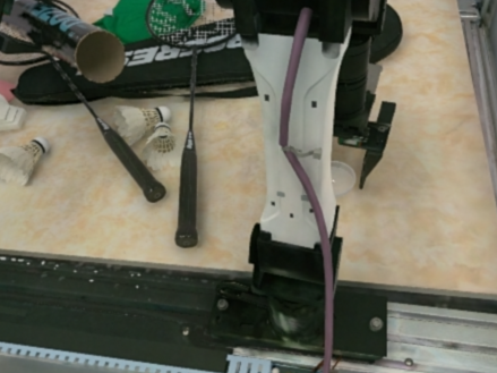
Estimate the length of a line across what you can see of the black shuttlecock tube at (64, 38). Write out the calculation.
Actual size ≈ 6.2 cm
Edges: (54, 56), (77, 18)
Apparent size = √((77 − 54)² + (56 − 18)²) = 44 px
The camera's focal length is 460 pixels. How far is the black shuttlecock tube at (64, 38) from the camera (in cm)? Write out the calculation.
Depth = focal length × actual size / apparent size = 460 × 6.2 / 44 = 64.8 cm
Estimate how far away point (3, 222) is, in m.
0.68
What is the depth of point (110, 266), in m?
0.64
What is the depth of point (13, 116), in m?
0.80
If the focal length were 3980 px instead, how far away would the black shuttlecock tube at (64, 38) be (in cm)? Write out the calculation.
Depth = focal length × actual size / apparent size = 3980 × 6.2 / 44 = 560.8 cm
